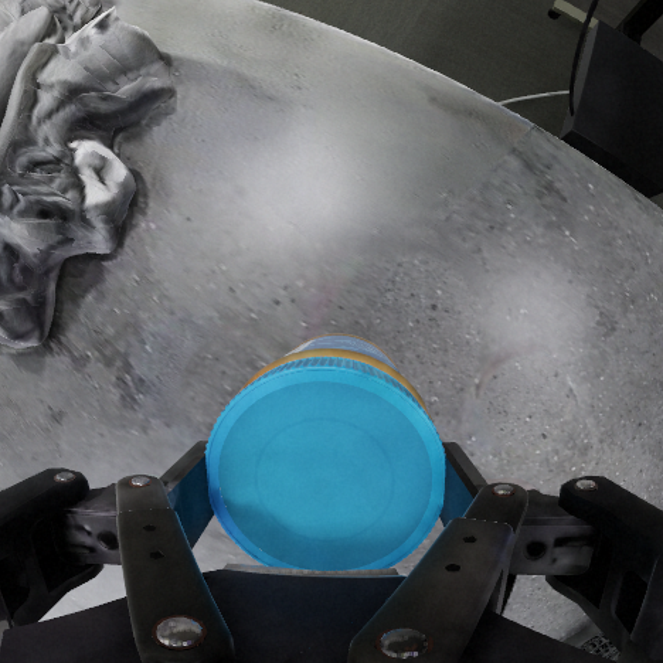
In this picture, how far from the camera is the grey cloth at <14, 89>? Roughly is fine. Approximately 9 inches.
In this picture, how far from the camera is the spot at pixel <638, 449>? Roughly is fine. Approximately 11 inches.
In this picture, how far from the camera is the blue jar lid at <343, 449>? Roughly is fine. Approximately 5 inches.
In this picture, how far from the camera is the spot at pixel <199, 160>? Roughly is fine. Approximately 11 inches.
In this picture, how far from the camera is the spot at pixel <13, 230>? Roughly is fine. Approximately 9 inches.
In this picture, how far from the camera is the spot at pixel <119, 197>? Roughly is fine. Approximately 11 inches.
